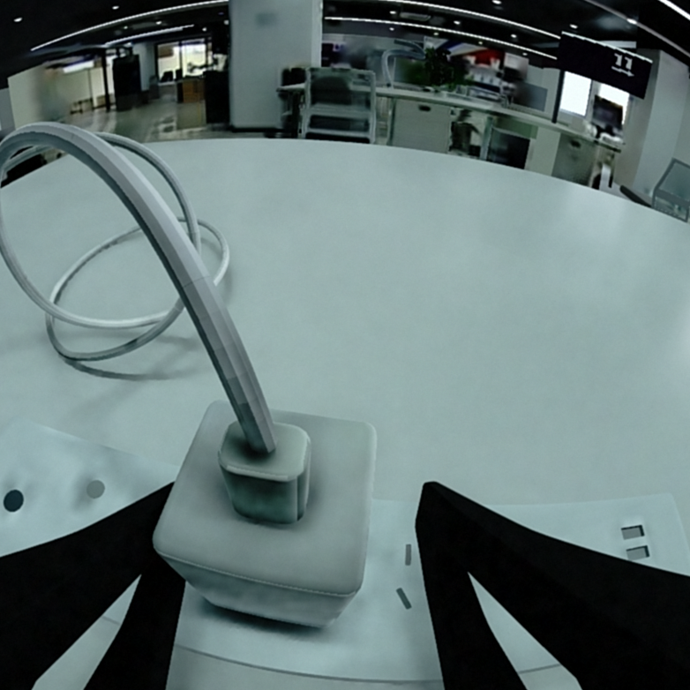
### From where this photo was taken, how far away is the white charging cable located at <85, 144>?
Around 0.035m

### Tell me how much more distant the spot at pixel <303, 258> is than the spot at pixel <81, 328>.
Around 0.071m

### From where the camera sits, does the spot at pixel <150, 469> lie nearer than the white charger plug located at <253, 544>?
No

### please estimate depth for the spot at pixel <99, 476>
Around 0.107m

